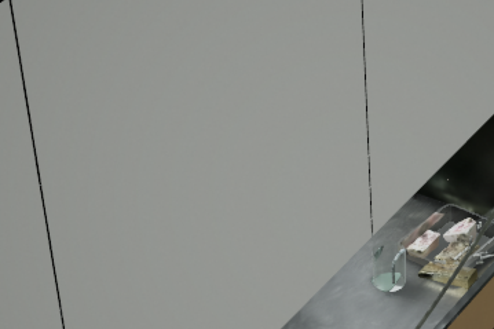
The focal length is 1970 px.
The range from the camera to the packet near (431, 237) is 14.0 feet.
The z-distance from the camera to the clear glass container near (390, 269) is 13.6 feet.
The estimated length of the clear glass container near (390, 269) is 0.4 feet.
